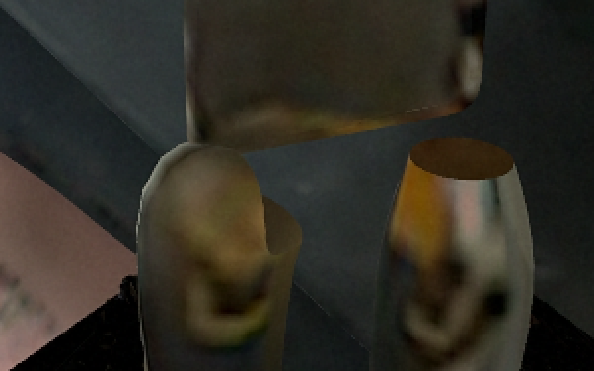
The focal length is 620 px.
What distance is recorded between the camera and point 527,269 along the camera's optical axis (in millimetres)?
76

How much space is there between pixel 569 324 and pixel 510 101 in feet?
0.234

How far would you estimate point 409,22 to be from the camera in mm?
71

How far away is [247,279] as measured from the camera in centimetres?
7.5

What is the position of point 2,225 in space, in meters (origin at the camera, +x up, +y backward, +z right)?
(-0.009, -0.159, -0.072)

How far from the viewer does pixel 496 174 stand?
0.073 meters

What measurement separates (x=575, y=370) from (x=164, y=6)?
0.108 m

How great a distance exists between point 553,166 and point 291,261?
0.303 feet

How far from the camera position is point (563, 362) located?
70 millimetres

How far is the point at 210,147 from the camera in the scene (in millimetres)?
79

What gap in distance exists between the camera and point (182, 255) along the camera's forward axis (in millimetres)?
75

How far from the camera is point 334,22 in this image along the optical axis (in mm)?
72

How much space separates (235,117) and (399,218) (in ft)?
0.080

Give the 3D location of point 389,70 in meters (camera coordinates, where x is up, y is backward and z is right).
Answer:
(0.014, -0.074, 0.011)

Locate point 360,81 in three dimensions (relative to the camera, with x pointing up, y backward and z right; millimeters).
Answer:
(13, -75, 8)

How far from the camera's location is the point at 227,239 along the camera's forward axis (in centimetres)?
7.3
